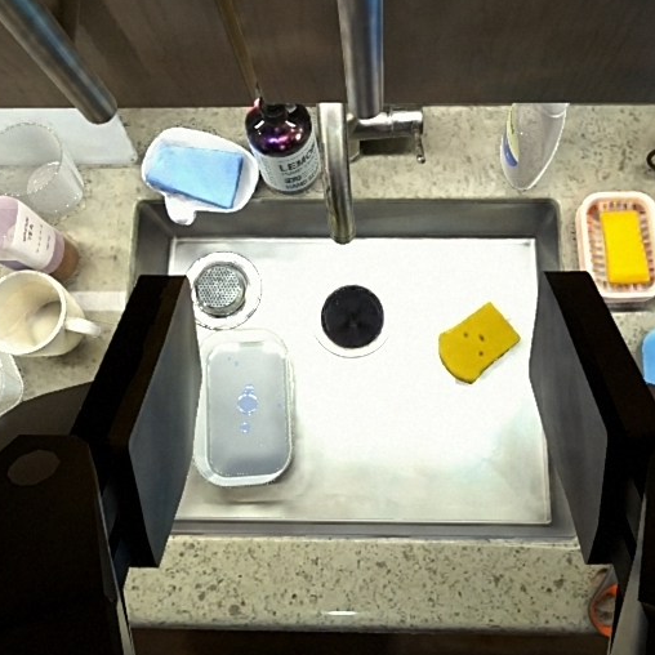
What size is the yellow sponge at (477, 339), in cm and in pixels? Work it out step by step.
Physical span ≈ 10.6 cm
Edge pixels: (444, 368), (504, 318)
Apparent span = √((504 − 444)² + (368 − 318)²) = 78 px
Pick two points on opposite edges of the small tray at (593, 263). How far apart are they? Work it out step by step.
Physical span ≈ 12.9 cm
Edge pixels: (615, 192), (626, 301)
Apparent span = √((626 − 615)² + (301 − 192)²) = 110 px
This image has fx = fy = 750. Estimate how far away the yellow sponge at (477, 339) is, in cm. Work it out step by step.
Distance from the camera = focal length × physical span / apparent span = 750 × 10.6 / 78 = 101.9 cm
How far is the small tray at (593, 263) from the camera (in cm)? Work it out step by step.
Distance from the camera = focal length × physical span / apparent span = 750 × 12.9 / 110 = 88.0 cm
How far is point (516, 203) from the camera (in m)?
0.936
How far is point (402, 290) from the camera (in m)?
1.056
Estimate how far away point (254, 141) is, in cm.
80.7
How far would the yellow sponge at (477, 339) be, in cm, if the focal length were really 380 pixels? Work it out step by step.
Distance from the camera = focal length × physical span / apparent span = 380 × 10.6 / 78 = 51.6 cm
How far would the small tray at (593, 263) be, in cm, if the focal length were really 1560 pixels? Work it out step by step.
Distance from the camera = focal length × physical span / apparent span = 1560 × 12.9 / 110 = 182.9 cm
